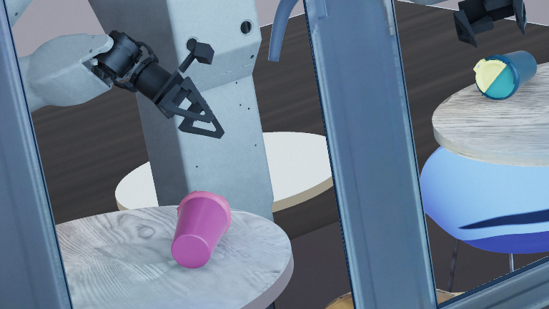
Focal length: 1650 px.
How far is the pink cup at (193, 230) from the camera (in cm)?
265.4
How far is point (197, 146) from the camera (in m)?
3.156
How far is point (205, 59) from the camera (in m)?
2.762
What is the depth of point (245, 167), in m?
3.224
